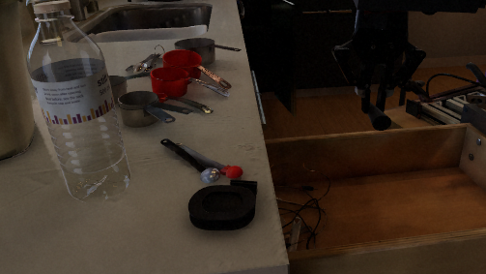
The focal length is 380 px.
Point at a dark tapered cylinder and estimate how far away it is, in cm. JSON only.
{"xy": [384, 123], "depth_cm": 53.7}
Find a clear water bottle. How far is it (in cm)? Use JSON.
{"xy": [63, 73], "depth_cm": 31.9}
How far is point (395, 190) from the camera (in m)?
0.648
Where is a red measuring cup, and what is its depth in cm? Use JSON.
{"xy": [173, 82], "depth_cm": 62.4}
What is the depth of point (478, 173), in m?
0.655
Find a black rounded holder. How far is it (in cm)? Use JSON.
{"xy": [218, 199], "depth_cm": 36.9}
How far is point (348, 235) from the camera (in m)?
0.550
